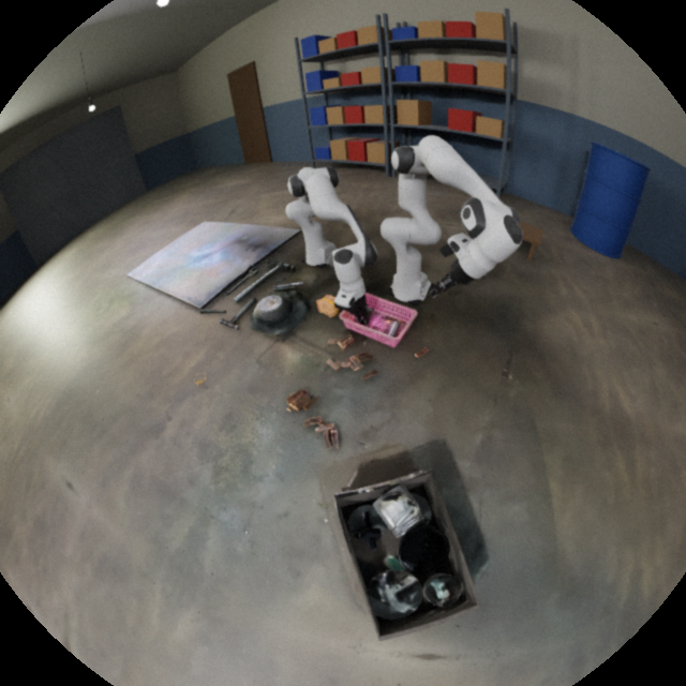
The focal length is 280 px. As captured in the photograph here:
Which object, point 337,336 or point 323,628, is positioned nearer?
point 323,628

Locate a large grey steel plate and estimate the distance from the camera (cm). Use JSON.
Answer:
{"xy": [232, 245], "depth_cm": 190.1}

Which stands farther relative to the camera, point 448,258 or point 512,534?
point 448,258

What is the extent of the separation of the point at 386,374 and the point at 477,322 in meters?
0.52

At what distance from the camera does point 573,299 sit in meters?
1.24

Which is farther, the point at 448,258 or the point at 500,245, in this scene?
the point at 448,258

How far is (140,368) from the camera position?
1.18 metres

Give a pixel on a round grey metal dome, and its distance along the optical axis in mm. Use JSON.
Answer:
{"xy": [277, 308], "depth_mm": 1274}

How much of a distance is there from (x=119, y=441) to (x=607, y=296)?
276.0 cm

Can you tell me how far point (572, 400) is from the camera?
853 millimetres

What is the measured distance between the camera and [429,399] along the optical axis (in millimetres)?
953

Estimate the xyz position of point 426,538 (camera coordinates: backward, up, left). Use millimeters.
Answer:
(-586, -500, -212)

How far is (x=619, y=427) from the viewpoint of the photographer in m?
0.72

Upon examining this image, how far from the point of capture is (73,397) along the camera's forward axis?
1.07m

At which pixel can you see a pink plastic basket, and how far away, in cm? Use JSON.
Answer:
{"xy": [369, 329], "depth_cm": 111.3}

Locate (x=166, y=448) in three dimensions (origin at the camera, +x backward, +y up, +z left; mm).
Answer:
(-882, -400, 667)

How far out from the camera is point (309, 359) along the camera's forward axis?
3.695ft

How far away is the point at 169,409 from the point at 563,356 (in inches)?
67.20

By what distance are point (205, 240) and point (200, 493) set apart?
198.8 cm

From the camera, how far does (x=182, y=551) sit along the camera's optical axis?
62.5 cm

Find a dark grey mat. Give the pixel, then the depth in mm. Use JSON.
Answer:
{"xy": [300, 301], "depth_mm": 1339}
